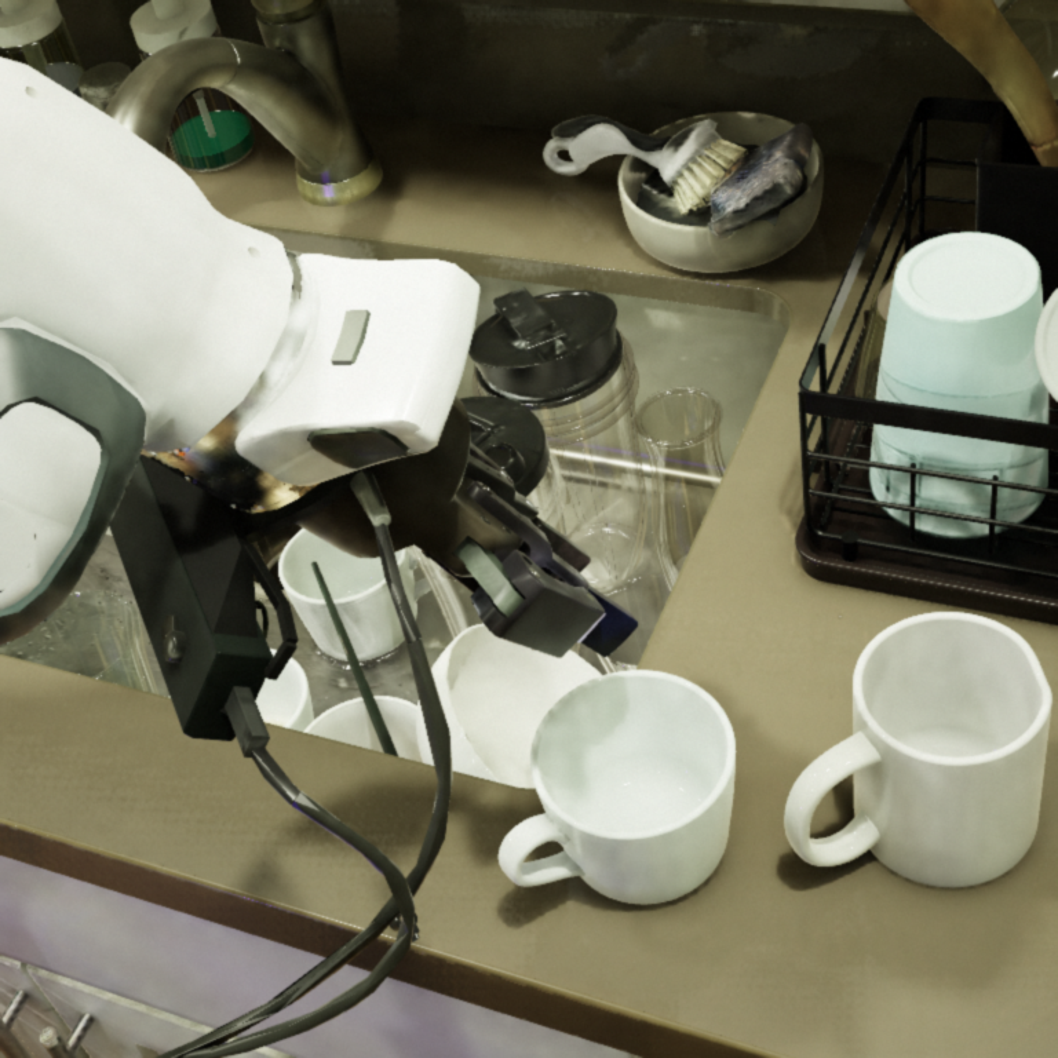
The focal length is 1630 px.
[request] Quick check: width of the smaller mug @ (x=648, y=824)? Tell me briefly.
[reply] Around 88 mm across.
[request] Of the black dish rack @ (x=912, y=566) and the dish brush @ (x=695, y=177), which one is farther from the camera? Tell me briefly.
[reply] The dish brush is further.
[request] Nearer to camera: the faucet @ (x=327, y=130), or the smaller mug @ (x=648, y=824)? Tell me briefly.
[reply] The nearer one is the smaller mug.
